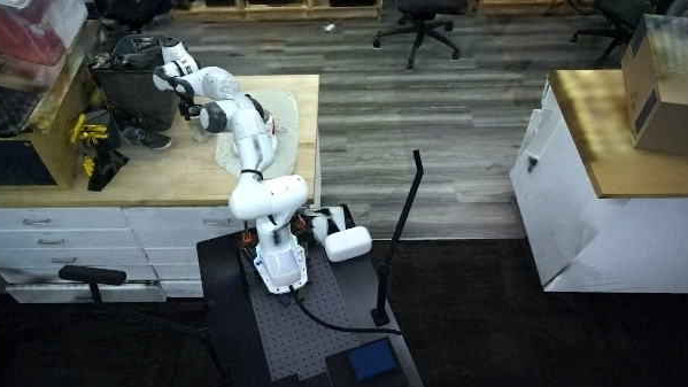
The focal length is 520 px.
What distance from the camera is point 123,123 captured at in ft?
7.65

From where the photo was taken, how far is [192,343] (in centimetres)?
261.1

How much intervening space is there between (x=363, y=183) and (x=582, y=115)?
134.7cm

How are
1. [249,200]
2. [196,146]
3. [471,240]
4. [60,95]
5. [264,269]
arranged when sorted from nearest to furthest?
[249,200], [264,269], [60,95], [196,146], [471,240]

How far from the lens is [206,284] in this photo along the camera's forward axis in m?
1.87

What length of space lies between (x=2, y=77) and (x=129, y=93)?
489mm

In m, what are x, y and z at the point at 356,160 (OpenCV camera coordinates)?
(0.083, -0.219, 3.422)

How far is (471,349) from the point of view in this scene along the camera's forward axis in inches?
101.37

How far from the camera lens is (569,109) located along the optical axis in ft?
8.01

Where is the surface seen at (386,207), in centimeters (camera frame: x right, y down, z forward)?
(25.8, 8.4, 316.2)

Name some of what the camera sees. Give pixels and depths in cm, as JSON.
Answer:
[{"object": "cabinet drawer", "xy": [45, 219], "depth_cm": 220.2}, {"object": "dark sneaker", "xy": [145, 139], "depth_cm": 225.6}]

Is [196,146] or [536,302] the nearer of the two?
[196,146]

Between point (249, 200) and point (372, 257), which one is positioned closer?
point (249, 200)

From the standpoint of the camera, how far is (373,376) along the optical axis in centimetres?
153.0

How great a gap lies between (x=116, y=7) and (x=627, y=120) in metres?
3.31

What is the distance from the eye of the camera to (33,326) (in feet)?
8.80

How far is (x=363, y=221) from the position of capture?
309.6cm

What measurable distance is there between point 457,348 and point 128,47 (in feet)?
6.89
